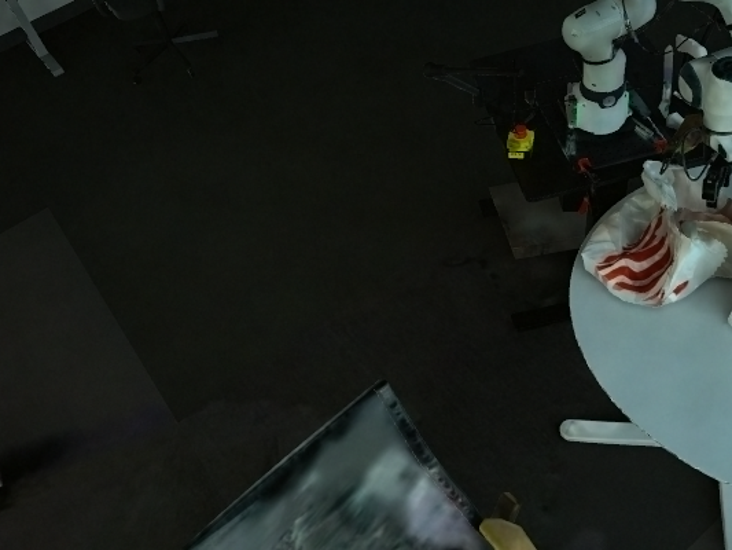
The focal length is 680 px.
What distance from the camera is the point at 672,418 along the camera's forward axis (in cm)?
145.7

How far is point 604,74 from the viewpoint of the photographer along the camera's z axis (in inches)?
73.18

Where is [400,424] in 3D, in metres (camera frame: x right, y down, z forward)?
(0.072, 0.314, 1.426)

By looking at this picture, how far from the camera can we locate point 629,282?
1628mm

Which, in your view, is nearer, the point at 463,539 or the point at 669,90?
the point at 463,539

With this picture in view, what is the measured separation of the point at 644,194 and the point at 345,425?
0.980 meters

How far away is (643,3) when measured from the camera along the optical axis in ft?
5.680

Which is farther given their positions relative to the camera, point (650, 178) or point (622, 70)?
point (622, 70)

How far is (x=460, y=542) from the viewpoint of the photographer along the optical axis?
63.19 inches

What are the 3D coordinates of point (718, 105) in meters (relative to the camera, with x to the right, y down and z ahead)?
(0.718, -0.345, 1.378)

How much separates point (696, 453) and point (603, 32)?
1.050m

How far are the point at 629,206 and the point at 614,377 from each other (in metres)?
0.469

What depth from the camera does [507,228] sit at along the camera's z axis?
274.2 centimetres

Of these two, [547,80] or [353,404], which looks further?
[547,80]

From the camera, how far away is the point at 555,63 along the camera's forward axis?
7.650ft

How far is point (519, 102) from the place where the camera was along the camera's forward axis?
223.7cm

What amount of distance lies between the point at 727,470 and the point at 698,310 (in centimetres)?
40.4
